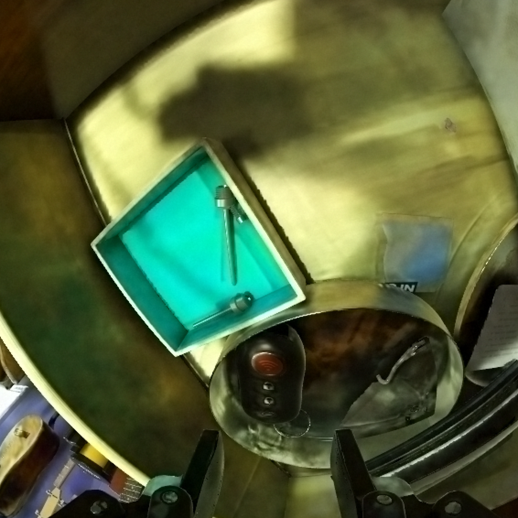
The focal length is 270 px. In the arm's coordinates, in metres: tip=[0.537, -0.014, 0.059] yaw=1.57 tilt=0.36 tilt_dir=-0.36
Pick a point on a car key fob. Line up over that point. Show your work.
Car key fob: pixel (263, 383)
Spot straight below the gripper: (284, 397)
Offset right in the picture ~ -0.010 m
Offset up in the picture ~ 0.011 m
Picture right, in the arm's axes = (cos(yaw), sin(yaw)) = (cos(1.57), sin(1.57)) = (0.001, 1.000)
Picture up, in the arm's axes = (-sin(yaw), cos(yaw)) = (-1.000, 0.001)
Move = offset right * picture right + offset up * picture up = -0.010 * (0.001, 1.000) + 0.011 * (-1.000, 0.001) = (-0.011, -0.010) m
New position = tip + move = (0.537, -0.014) + (-0.011, -0.010) = (0.526, -0.024) m
Distance to move = sqrt((-0.011)**2 + (-0.010)**2) = 0.015 m
Already lined up (within 0.02 m)? 0.015 < 0.02, so yes
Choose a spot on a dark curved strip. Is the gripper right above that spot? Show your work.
Dark curved strip: pixel (462, 449)
Spot straight below the gripper: (284, 397)
Offset right in the picture ~ 0.110 m
Offset up in the picture ~ -0.041 m
Picture right, in the arm's axes = (cos(yaw), sin(yaw)) = (cos(1.57), sin(1.57)) = (0.001, 1.000)
Picture up, in the arm's axes = (-sin(yaw), cos(yaw)) = (-1.000, 0.001)
Move = offset right * picture right + offset up * picture up = 0.110 * (0.001, 1.000) + (-0.041) * (-1.000, 0.001) = (0.041, 0.110) m
New position = tip + move = (0.537, -0.014) + (0.041, 0.110) = (0.578, 0.096) m
Distance to move = sqrt(0.041**2 + 0.110**2) = 0.117 m
Lined up (within 0.02 m)? 0.117 >= 0.02, so no
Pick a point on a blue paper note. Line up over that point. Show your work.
Blue paper note: pixel (420, 261)
Spot straight below the gripper: (284, 397)
Offset right in the picture ~ 0.055 m
Offset up in the picture ~ 0.065 m
Picture right, in the arm's axes = (cos(yaw), sin(yaw)) = (cos(1.57), sin(1.57)) = (0.001, 1.000)
Picture up, in the arm's axes = (-sin(yaw), cos(yaw)) = (-1.000, 0.001)
Move = offset right * picture right + offset up * picture up = 0.055 * (0.001, 1.000) + 0.065 * (-1.000, 0.001) = (-0.065, 0.055) m
New position = tip + move = (0.537, -0.014) + (-0.065, 0.055) = (0.472, 0.041) m
Distance to move = sqrt((-0.065)**2 + 0.055**2) = 0.085 m
Already lined up (within 0.02 m)? 0.085 >= 0.02, so no
